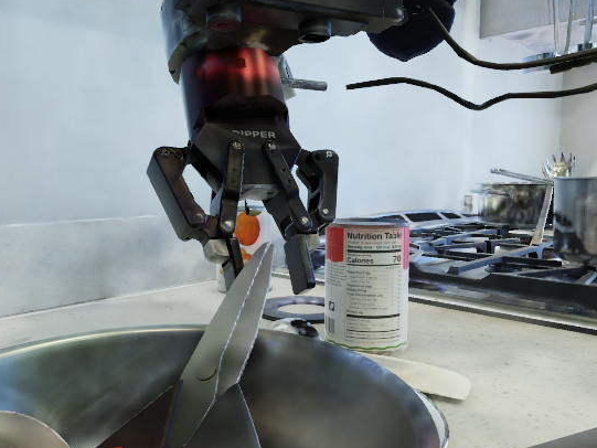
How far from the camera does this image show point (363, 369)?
21.6 cm

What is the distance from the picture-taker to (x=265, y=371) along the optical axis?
0.254 m

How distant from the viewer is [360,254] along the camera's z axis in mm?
452

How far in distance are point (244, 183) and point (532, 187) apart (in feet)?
2.874

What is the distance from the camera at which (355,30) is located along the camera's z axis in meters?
0.363

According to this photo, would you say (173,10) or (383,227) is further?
(383,227)

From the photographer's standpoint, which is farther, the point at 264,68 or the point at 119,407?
the point at 264,68

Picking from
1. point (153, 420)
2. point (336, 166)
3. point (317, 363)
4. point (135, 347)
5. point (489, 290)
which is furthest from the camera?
point (489, 290)

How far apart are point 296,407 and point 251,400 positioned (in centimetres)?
2.5

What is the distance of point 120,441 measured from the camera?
0.211 metres

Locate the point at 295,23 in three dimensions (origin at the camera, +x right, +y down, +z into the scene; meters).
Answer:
(-0.003, -0.128, 0.345)

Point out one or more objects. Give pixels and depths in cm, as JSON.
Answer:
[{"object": "can", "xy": [384, 243], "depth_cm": 45.2}, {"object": "kitchen shears", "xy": [214, 416], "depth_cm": 21.3}, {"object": "hanging utensil", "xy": [557, 28], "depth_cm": 124.3}]

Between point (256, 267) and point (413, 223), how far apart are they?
850 mm

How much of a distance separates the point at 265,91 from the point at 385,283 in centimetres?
19.4

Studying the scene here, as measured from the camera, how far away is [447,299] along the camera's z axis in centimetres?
63.0

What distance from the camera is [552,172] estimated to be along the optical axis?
3.651 ft

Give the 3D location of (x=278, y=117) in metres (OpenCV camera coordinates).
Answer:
(-0.015, -0.077, 0.390)

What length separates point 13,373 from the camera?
228 mm
